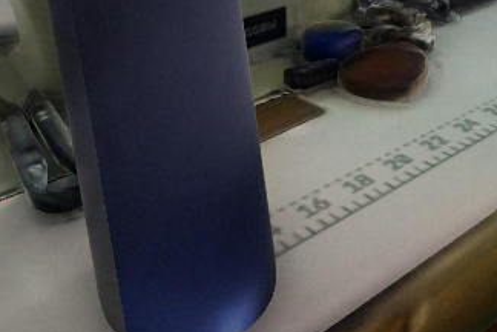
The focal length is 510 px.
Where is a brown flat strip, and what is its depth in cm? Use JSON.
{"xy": [270, 125], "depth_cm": 21.1}
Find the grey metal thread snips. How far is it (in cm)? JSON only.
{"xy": [49, 202], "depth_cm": 16.7}
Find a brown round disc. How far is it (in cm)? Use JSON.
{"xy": [364, 79], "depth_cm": 22.7}
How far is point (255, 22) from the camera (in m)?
0.271
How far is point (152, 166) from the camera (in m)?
0.100
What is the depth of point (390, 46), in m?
0.259
